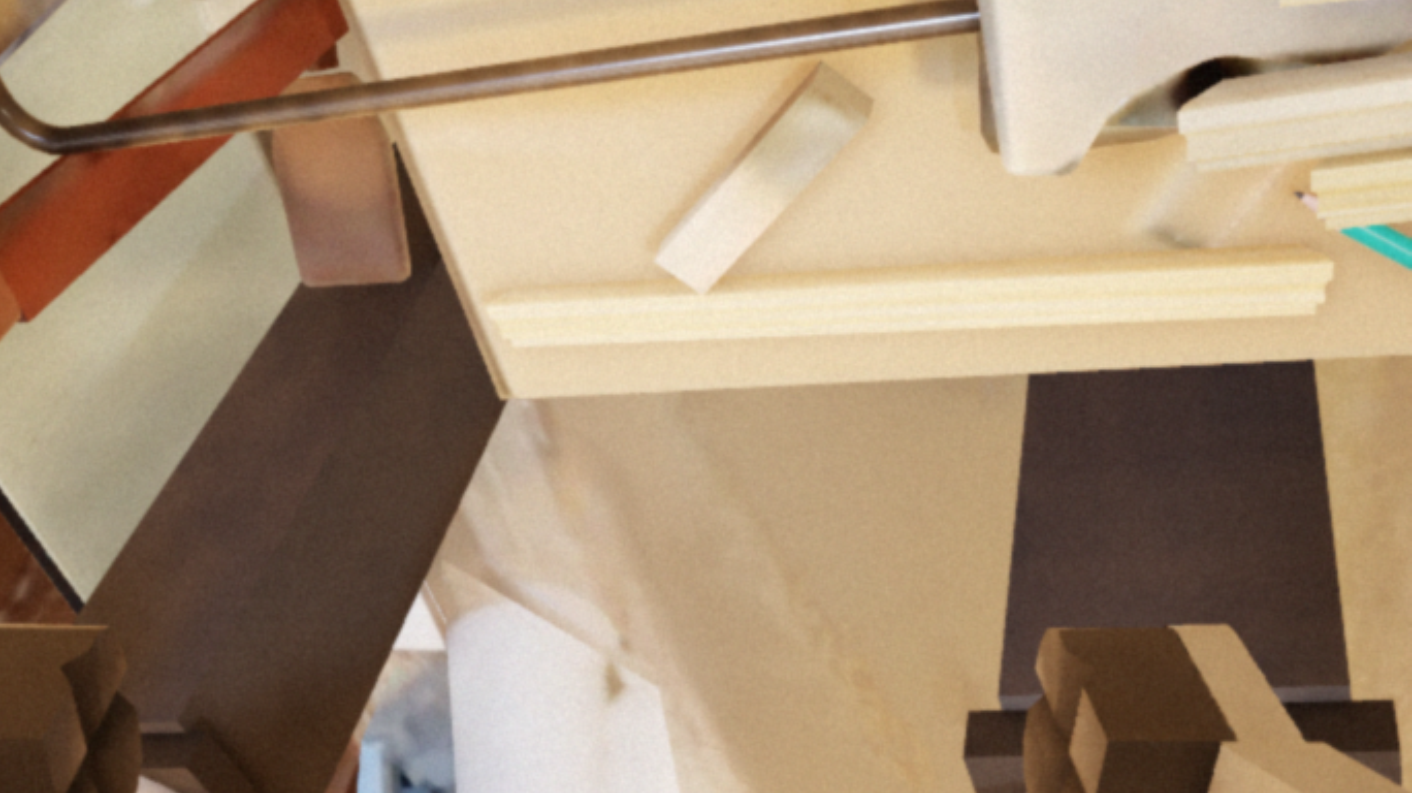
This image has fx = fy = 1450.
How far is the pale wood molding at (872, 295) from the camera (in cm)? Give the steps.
True span ≈ 28.4 cm
Opposite edges: (487, 312), (1331, 277)
Span in pixels = sqrt((1331 - 487)^2 + (312 - 277)^2) = 845 px
Distance = focal length * true span / span in pixels = 1450 * 28.4 / 845 = 48.7 cm
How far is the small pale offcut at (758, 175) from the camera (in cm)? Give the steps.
True span ≈ 2.3 cm
Opposite edges: (737, 156), (790, 203)
Span in pixels = sqrt((790 - 737)^2 + (203 - 156)^2) = 71 px
Distance = focal length * true span / span in pixels = 1450 * 2.3 / 71 = 47.0 cm
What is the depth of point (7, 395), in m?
1.177
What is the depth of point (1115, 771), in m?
0.108
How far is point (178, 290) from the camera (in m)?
1.387
